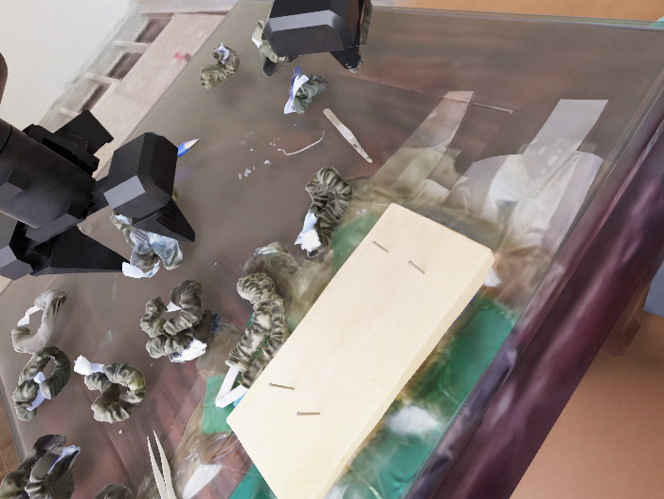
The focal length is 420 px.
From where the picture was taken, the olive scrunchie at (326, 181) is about 32.8 centimeters away.
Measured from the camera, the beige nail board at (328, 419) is 24.9 centimeters away.
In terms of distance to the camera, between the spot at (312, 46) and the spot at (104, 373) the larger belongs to the spot at (104, 373).
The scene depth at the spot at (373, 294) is 26.8 centimeters.
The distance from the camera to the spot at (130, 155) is 31.5 centimeters.
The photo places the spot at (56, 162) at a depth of 31.3 centimeters.
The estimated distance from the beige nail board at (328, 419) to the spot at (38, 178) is 25.7 centimeters.
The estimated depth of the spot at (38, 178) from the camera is 30.0 centimeters.
